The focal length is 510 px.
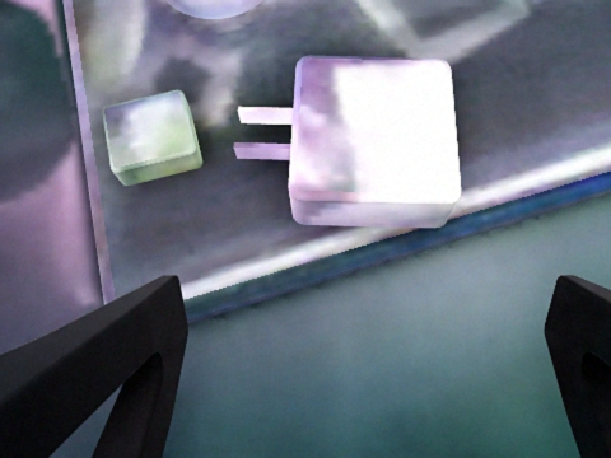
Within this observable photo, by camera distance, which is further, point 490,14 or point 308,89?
point 490,14

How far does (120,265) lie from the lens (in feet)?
0.475

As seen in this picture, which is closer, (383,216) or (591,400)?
(591,400)

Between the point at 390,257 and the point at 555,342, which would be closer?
the point at 555,342

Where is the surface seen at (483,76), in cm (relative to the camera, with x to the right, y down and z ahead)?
(5.9, -5.0, 16.5)

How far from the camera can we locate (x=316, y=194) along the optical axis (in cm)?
13.1

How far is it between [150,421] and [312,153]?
0.078 meters

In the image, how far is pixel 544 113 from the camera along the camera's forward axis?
15.9 cm

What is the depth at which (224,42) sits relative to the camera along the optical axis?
6.87 inches

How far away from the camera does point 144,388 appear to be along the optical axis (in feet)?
0.282

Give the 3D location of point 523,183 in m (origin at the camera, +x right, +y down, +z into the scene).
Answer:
(0.066, -0.014, 0.150)

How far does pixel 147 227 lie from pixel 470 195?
95 mm

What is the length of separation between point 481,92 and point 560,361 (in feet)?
0.329

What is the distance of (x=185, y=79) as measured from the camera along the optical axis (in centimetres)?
16.9

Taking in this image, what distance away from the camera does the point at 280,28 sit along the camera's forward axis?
0.176 meters

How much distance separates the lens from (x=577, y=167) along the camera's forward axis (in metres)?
0.151

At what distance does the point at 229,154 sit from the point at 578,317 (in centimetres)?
10.8
